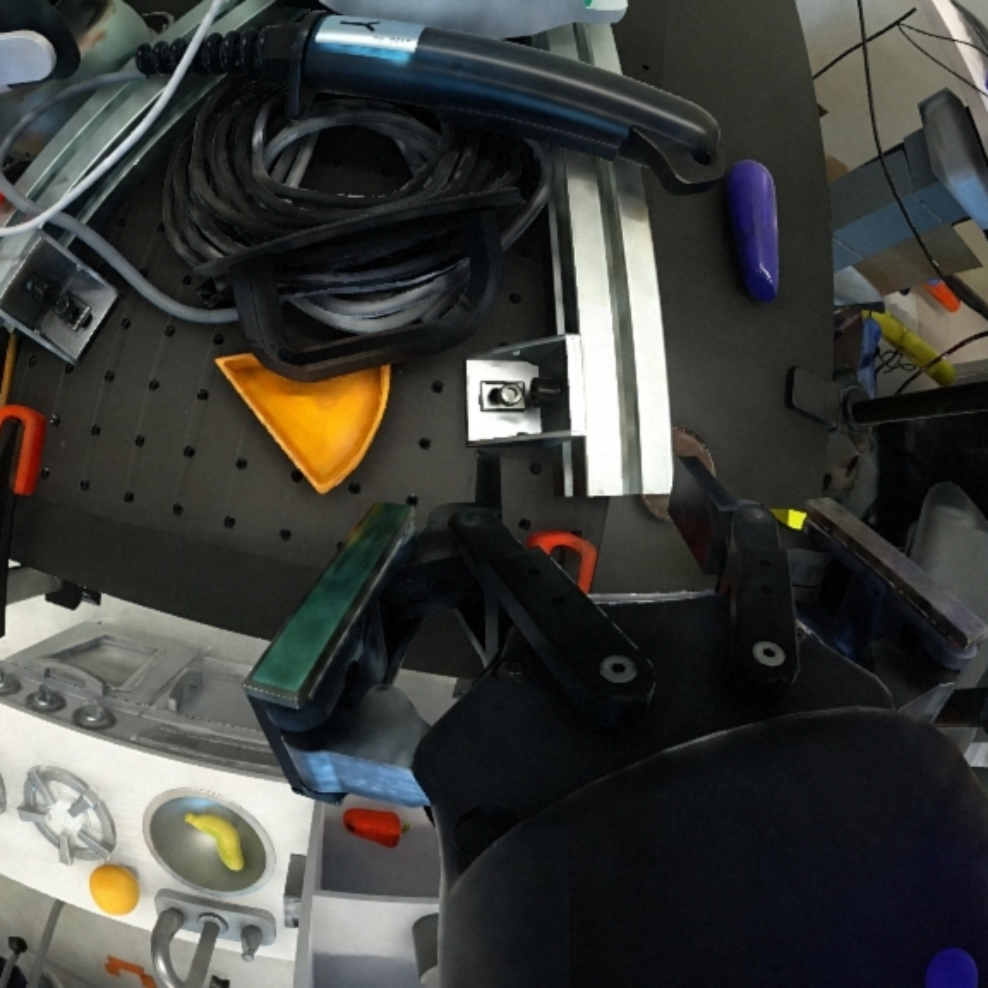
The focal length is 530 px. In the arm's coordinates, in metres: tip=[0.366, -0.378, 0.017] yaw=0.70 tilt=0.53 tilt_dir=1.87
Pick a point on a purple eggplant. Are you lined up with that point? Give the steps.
Purple eggplant: at (759, 187)
Where the gripper would land: (529, 481)
Offset right in the image ≈ 0.147 m
Offset up in the image ≈ 0.179 m
Image right, in the arm's axes = (cos(yaw), sin(yaw)) = (cos(0.70), sin(0.70)) = (0.765, 0.644)
Image up, in the arm's axes = (-sin(yaw), cos(yaw)) = (-0.644, 0.765)
Move = offset right * image right + offset up * image up = 0.147 * (0.765, 0.644) + 0.179 * (-0.644, 0.765) = (-0.003, 0.232) m
Goal = tip + move = (0.366, -0.378) + (-0.003, 0.232) = (0.363, -0.146) m
Length of the move = sqrt((-0.003)^2 + 0.232^2) = 0.232 m
Lined up (within 0.02 m)? 0.232 >= 0.02, so no
